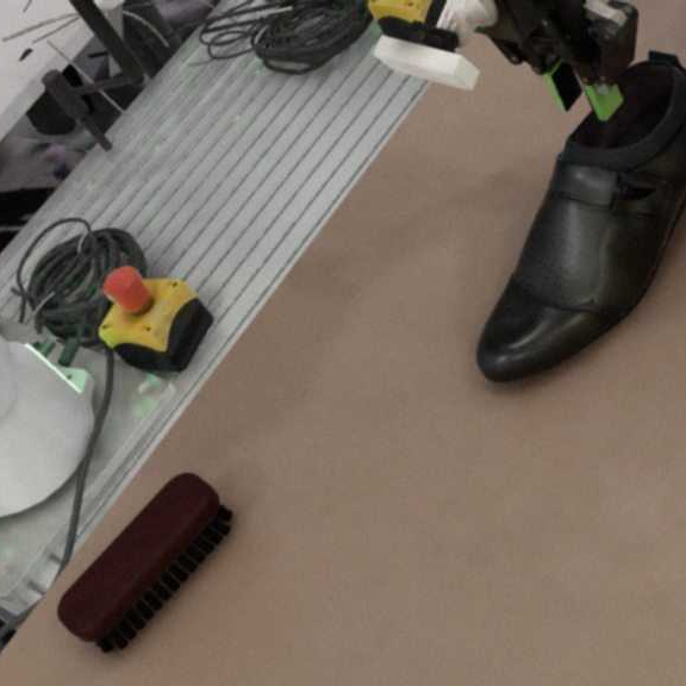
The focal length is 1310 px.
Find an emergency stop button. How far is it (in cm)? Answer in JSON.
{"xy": [168, 307], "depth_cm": 129.1}
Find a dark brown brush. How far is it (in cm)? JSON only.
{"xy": [145, 548], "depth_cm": 93.5}
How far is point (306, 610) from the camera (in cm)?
89.6
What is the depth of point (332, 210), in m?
1.385
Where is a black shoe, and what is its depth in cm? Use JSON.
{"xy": [559, 312], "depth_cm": 92.8}
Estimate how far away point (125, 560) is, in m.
0.936
